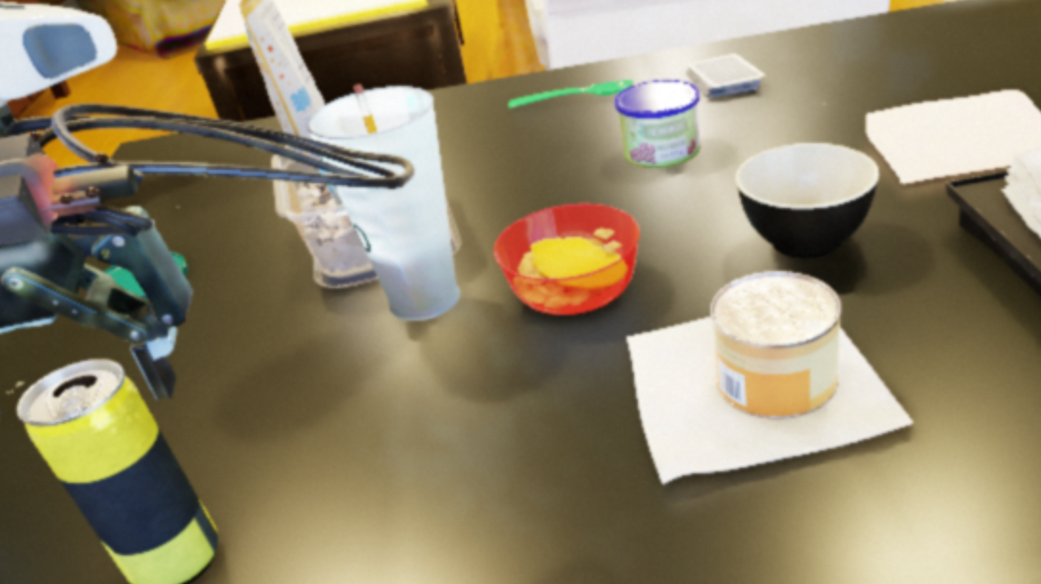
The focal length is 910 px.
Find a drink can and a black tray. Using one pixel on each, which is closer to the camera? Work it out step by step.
Drink can: at (172, 525), depth ~ 52.6 cm
Black tray: at (998, 224), depth ~ 70.4 cm
Comparison: 52.6 < 70.4
Closer to the camera: drink can
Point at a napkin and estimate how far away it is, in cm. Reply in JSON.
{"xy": [724, 436], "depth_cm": 59.3}
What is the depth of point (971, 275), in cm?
71.4
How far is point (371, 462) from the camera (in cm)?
62.1
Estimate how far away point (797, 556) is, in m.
0.513
